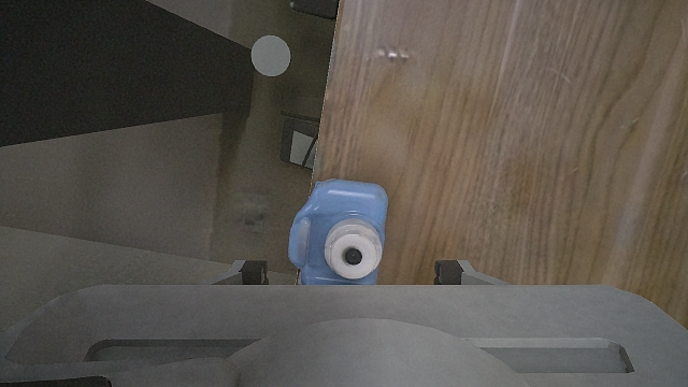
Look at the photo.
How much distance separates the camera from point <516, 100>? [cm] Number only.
28.9
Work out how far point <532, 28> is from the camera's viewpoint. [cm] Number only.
28.0
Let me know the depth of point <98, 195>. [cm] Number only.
119.7
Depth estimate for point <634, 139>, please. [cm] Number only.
29.4
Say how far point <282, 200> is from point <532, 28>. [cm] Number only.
96.9
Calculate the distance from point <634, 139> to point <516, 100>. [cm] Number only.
8.4
